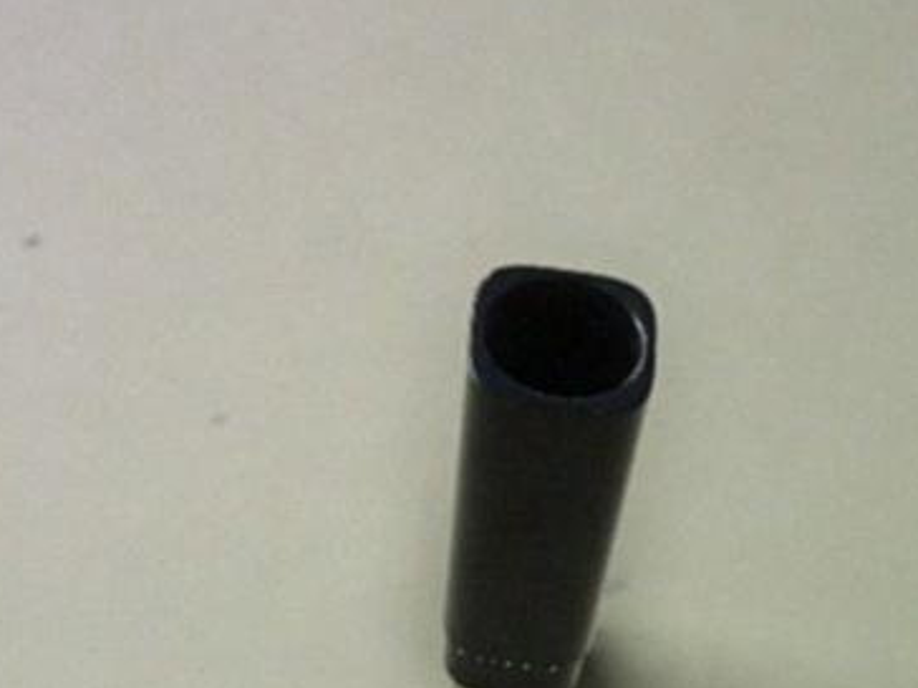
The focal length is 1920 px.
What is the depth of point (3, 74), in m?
0.166
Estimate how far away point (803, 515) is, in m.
0.145
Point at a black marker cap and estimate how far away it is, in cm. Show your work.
Position in the image: (566, 419)
Opposite edges: (454, 475), (627, 492)
Span in the image = √((627 - 454)² + (492 - 475)²) = 174 px
True span ≈ 1.0 cm
Depth = focal length · true span / span in the image = 1920 · 1.0 / 174 = 11.0 cm
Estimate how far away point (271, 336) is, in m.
0.152
